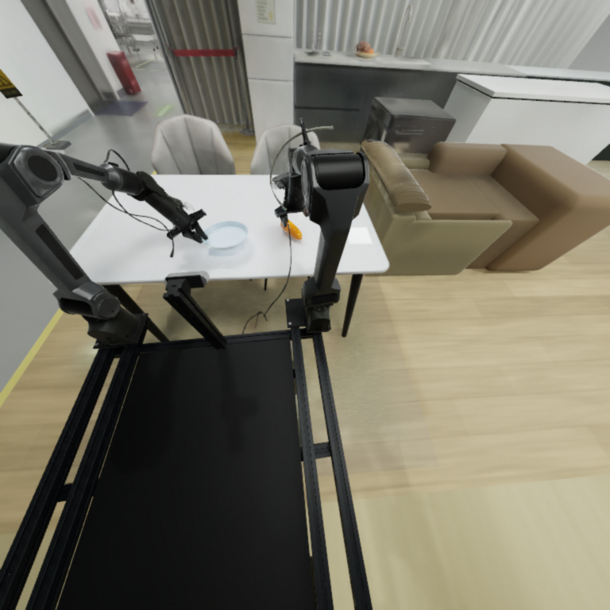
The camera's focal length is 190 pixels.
For pixel (322,179) versus pixel (263,154), closer to the camera is pixel (322,179).
From the lens, the light blue plate at (225,236) is about 78.4 cm away.
Between the light blue plate at (225,236) and pixel (263,154), the distance is 74.4 cm.
Out of pixel (221,239) and pixel (86,550), closest to the camera is pixel (86,550).
The estimated depth of pixel (287,209) from the camera is 62.6 cm.
In camera coordinates, pixel (282,416) has a depth of 54.0 cm.
